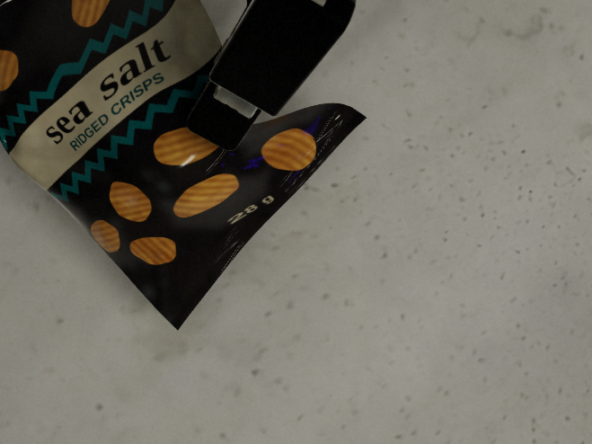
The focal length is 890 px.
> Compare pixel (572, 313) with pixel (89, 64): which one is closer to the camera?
Pixel (89, 64)
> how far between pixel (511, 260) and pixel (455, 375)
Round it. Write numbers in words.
Seven centimetres
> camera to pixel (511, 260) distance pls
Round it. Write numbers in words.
Forty-seven centimetres
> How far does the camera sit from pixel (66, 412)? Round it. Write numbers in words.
Forty-five centimetres
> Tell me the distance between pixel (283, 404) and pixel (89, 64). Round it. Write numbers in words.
Twenty centimetres
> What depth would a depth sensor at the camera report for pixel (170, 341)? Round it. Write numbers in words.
Forty-five centimetres
